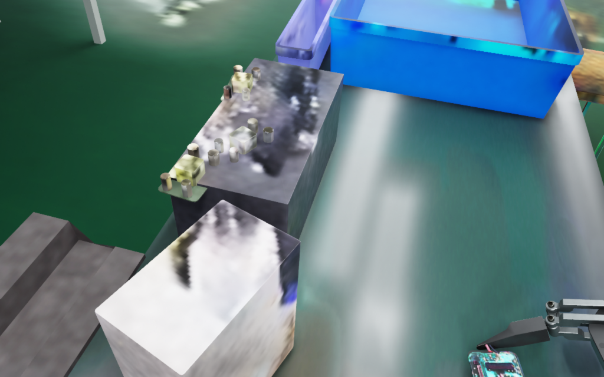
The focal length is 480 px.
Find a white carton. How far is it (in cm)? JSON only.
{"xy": [174, 304], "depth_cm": 29.5}
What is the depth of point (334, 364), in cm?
42.8
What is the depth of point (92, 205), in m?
1.543
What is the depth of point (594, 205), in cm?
59.7
